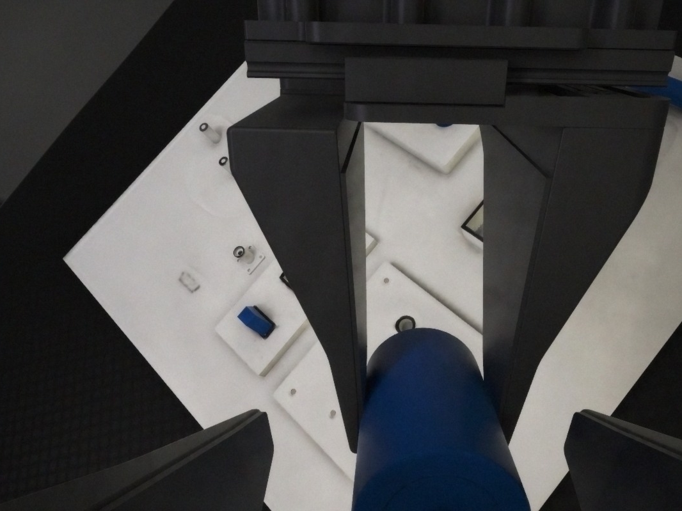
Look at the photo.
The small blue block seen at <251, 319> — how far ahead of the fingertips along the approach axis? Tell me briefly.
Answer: 18.8 centimetres in the pointing direction.
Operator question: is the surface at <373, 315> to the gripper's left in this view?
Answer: Yes.
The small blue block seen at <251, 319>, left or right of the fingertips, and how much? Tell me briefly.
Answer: Maybe 9.4 centimetres to the left.
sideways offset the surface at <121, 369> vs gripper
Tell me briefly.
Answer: Approximately 20.2 centimetres to the left.
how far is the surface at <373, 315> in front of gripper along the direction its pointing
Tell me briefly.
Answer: Still 18.8 centimetres.
